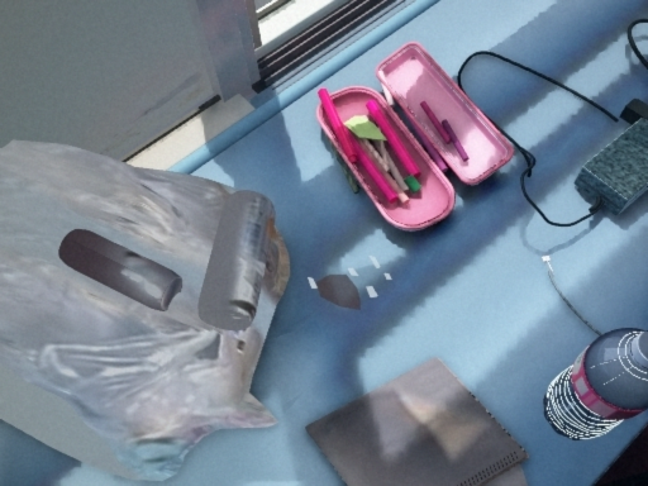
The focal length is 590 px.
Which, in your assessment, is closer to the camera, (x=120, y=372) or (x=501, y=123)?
(x=120, y=372)

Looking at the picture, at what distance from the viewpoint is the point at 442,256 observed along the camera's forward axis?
0.703 metres

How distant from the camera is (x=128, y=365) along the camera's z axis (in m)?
0.564

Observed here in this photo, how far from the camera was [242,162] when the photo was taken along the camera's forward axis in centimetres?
78.7

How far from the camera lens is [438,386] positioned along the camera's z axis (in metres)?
0.619

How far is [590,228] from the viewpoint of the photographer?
0.712 meters

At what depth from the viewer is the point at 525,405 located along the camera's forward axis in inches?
24.10

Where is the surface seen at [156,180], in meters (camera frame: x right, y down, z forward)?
(-0.191, -0.071, 0.667)

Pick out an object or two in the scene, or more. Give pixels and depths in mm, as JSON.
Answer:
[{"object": "clear water bottle", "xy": [604, 382], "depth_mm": 461}, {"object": "pink pencil case", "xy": [461, 136], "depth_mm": 760}, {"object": "silver can", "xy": [239, 238], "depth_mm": 599}, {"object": "pink pen", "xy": [323, 98], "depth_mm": 784}, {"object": "dark rounded cylinder", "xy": [148, 287], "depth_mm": 565}]

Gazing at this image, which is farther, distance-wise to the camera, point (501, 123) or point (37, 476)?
point (501, 123)

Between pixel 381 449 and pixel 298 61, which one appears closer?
pixel 381 449

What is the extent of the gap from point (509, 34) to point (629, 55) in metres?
0.172

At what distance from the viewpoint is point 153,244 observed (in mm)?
623

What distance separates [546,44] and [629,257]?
0.359 meters

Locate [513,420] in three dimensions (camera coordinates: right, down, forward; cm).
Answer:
(19.6, 18.4, 60.5)

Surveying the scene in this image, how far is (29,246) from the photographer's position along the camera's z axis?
0.605 metres

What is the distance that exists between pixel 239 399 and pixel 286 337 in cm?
8.6

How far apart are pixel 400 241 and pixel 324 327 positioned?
144mm
